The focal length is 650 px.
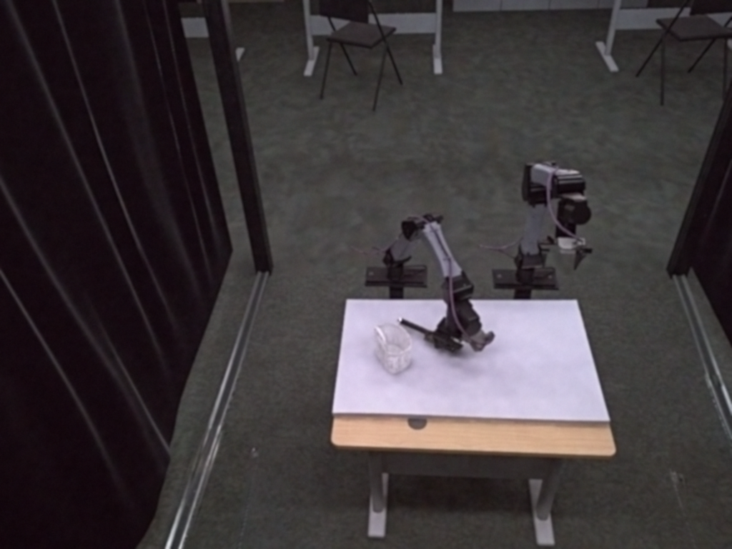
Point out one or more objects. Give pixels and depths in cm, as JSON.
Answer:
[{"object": "white plastic basket", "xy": [383, 356], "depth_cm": 201.0}]

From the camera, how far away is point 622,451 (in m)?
2.488

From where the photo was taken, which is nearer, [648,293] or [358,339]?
[358,339]

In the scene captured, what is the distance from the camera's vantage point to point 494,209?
3.725 m

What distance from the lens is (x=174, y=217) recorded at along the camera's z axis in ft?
8.671

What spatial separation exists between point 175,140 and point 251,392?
1.092 metres

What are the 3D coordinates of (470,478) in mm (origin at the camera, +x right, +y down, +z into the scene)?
(393, 766, 2426)

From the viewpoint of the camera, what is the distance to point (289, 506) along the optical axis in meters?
2.370

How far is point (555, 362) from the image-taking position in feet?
6.611

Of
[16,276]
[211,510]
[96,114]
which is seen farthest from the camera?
[211,510]

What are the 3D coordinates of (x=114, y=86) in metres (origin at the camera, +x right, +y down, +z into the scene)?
(-0.810, -0.605, 2.083)

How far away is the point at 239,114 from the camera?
2.764 meters

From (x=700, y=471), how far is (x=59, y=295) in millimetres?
2285

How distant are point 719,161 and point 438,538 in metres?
1.962

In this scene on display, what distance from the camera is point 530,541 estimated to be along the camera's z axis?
7.328 ft

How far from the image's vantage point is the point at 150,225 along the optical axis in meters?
2.368

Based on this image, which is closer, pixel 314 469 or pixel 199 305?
pixel 314 469

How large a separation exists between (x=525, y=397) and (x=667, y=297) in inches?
61.80
